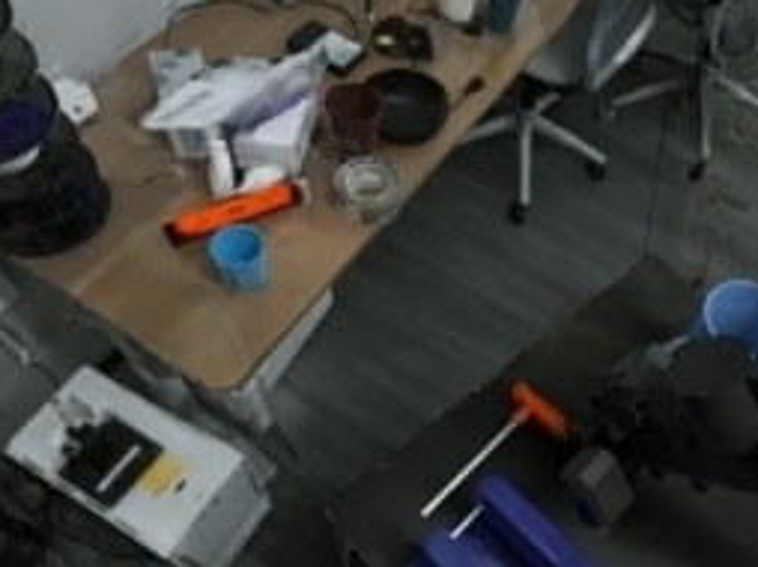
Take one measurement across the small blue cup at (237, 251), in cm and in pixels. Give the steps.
True size ≈ 10.3 cm
Endpoints: (237, 223), (237, 292)
Apparent size = 292 − 223 = 69 px
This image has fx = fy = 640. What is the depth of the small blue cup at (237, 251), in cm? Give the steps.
Depth = focal length × true size ÷ apparent size = 640 × 10.3 ÷ 69 = 95.5 cm
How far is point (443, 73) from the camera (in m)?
1.280
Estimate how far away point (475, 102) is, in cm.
125.0
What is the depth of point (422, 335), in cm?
182.6
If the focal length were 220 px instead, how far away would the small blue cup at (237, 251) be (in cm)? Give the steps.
Depth = focal length × true size ÷ apparent size = 220 × 10.3 ÷ 69 = 32.8 cm
